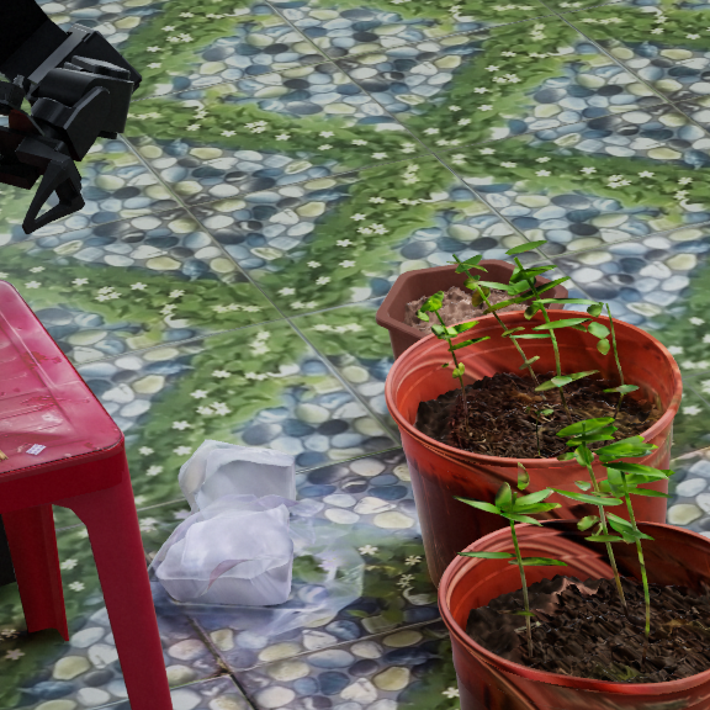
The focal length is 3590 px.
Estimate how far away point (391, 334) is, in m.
4.545
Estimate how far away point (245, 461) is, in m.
4.387
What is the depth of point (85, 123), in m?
3.872
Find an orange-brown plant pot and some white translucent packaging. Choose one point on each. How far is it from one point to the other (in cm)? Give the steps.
Orange-brown plant pot: at (518, 623), depth ≈ 386.5 cm
White translucent packaging: at (216, 561), depth ≈ 426.6 cm
Gap in the image plane ≈ 33.1 cm
Depth gap = 426.6 − 386.5 = 40.1 cm
Straight-line distance = √(gap in the image plane² + depth gap²) = √(33.1² + 40.1²) = 52.0 cm
